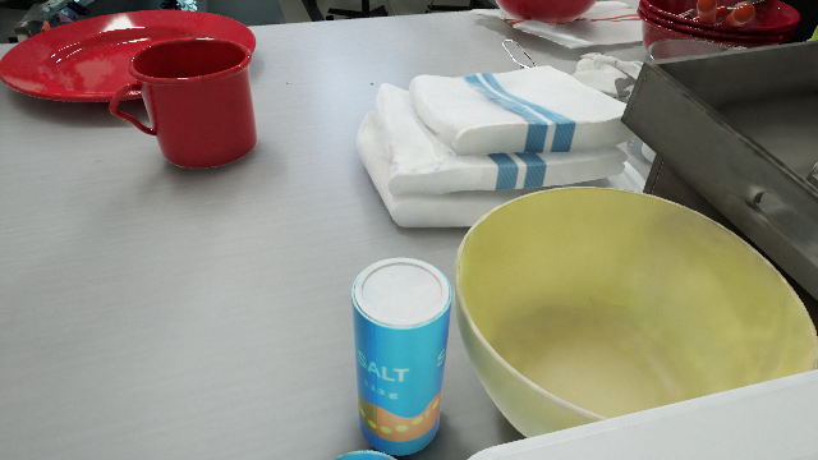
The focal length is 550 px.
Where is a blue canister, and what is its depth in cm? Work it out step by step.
Location: (390, 382)
Endpoints: (355, 357), (446, 357)
Span in the image = 446 − 355 = 91 px
Actual span ≈ 3.8 cm
Distance from the camera = focal length × actual span / span in the image = 550 × 3.8 / 91 = 23.0 cm
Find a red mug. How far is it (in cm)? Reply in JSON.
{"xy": [203, 133], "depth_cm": 42.8}
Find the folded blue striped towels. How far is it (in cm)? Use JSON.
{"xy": [577, 125], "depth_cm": 39.2}
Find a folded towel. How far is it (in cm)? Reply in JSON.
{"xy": [436, 171], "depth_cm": 37.7}
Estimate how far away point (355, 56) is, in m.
0.65
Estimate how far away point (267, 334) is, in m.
0.32
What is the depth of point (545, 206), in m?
0.30
